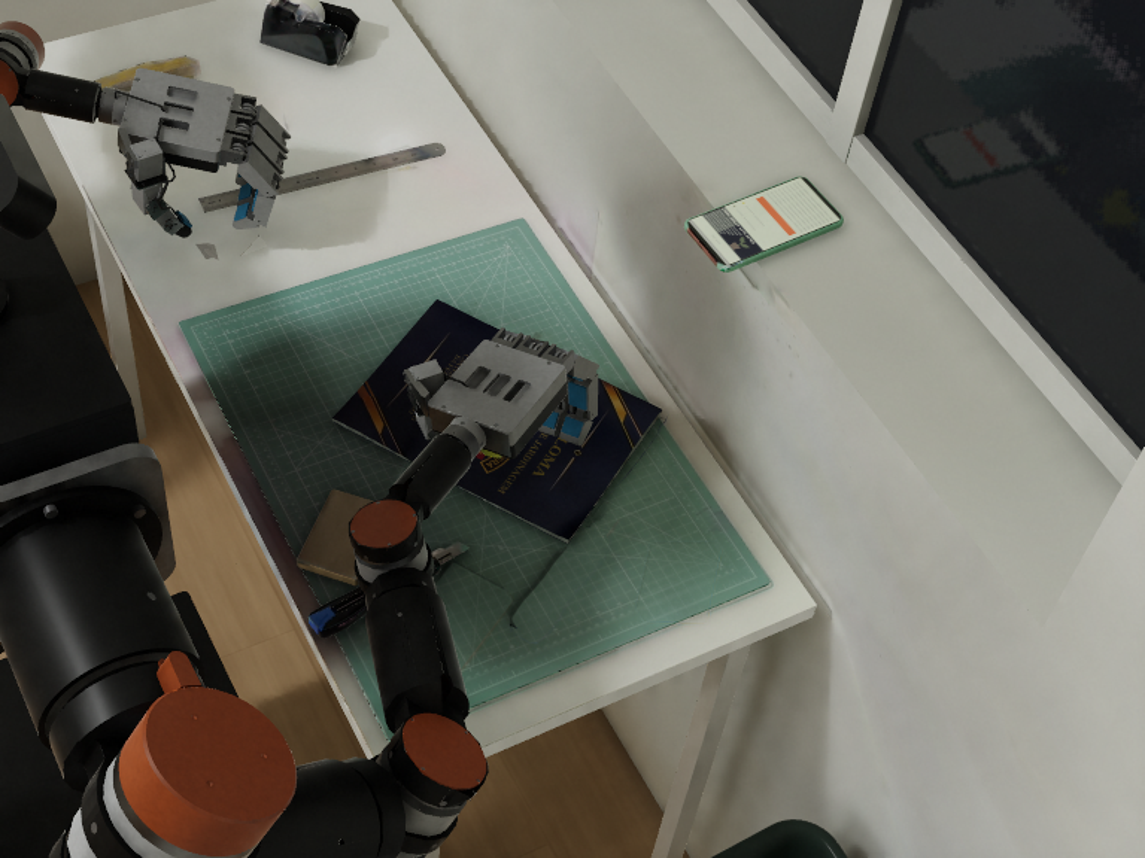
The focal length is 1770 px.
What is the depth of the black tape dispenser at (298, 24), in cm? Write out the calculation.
Real size ≈ 12.5 cm
Edges: (264, 14), (354, 41)
Size in the image = sqrt((354 - 264)^2 + (41 - 14)^2) = 94 px
Distance from the camera = focal length * real size / size in the image = 1770 * 12.5 / 94 = 235.4 cm
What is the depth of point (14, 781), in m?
2.19
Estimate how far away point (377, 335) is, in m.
2.11
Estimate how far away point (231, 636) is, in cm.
277.5
